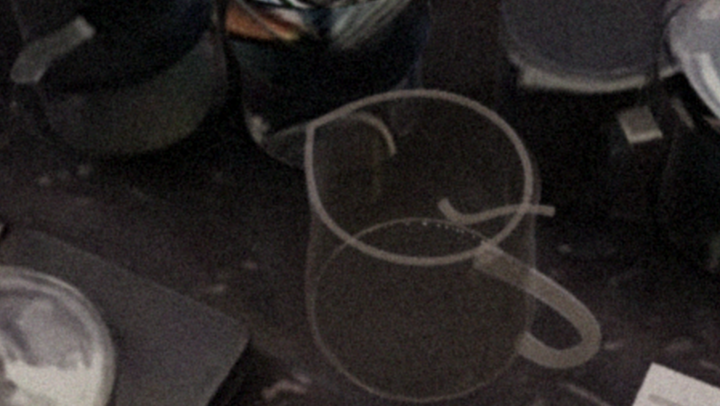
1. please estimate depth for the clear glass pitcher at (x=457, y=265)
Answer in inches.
23.6
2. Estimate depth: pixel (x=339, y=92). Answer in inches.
23.0
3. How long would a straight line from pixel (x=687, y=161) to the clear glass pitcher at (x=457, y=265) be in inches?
4.5
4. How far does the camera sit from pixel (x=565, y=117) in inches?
22.0
